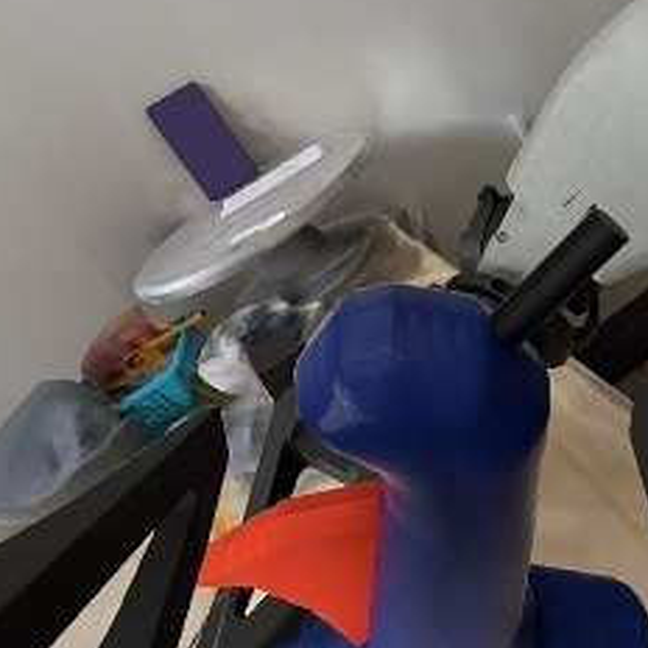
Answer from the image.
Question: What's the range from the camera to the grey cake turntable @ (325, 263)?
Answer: It's roughly 70.6 centimeters from the lens.

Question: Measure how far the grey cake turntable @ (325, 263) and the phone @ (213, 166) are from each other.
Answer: 25.8 centimeters

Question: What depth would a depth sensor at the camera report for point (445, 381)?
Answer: I'd estimate 8.8 centimeters.

